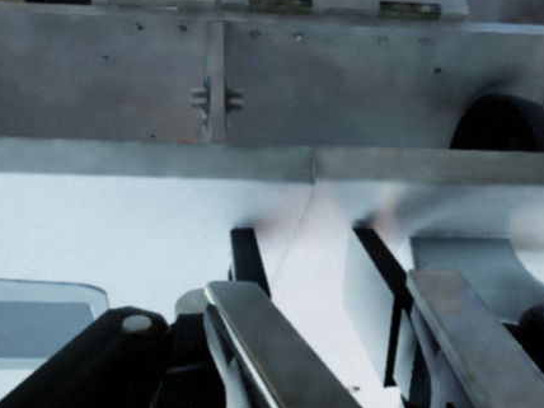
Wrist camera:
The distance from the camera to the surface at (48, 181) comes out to 14.0 cm.
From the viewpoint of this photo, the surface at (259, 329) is 10.1 cm away.
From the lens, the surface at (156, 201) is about 15.1 cm away.
